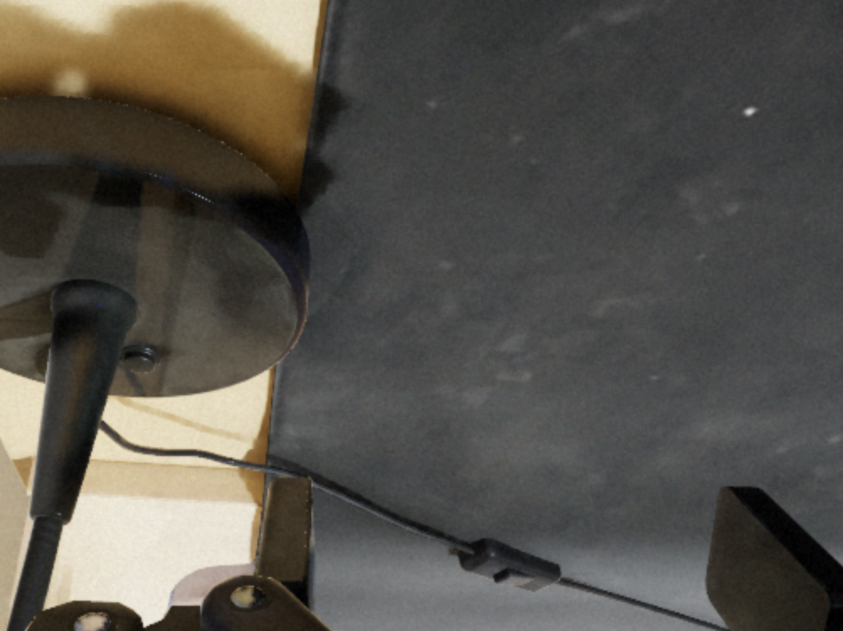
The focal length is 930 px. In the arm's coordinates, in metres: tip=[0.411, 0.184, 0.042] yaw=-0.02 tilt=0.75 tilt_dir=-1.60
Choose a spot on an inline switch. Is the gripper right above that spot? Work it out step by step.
Inline switch: pixel (532, 571)
Going straight down, the gripper lands at: (473, 111)
Error right in the picture ≈ 0.063 m
Error up in the picture ≈ -0.268 m
Picture right, in the arm's axes = (cos(yaw), sin(yaw)) = (cos(-0.02), sin(-0.02)) = (1.000, -0.020)
Picture up, in the arm's axes = (-sin(yaw), cos(yaw)) = (0.020, 1.000)
Move = error right * picture right + error up * picture up = 0.063 * (1.000, -0.020) + (-0.268) * (0.020, 1.000) = (0.058, -0.269) m
Target = tip + move = (0.411, 0.184) + (0.058, -0.269) = (0.469, -0.085) m
Length of the move = sqrt(0.058^2 + (-0.269)^2) = 0.275 m
Lined up (within 0.02 m)? 0.275 >= 0.02, so no
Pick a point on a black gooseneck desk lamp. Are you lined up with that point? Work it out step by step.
Black gooseneck desk lamp: pixel (2, 229)
Going straight down, the gripper lands at: (473, 111)
Error right in the picture ≈ -0.117 m
Error up in the picture ≈ -0.025 m
Picture right, in the arm's axes = (cos(yaw), sin(yaw)) = (cos(-0.02), sin(-0.02)) = (1.000, -0.020)
Picture up, in the arm's axes = (-sin(yaw), cos(yaw)) = (0.020, 1.000)
Move = error right * picture right + error up * picture up = -0.117 * (1.000, -0.020) + (-0.025) * (0.020, 1.000) = (-0.118, -0.023) m
Target = tip + move = (0.411, 0.184) + (-0.118, -0.023) = (0.293, 0.161) m
Length of the move = sqrt((-0.118)^2 + (-0.023)^2) = 0.120 m
Lined up (within 0.02 m)? 0.120 >= 0.02, so no
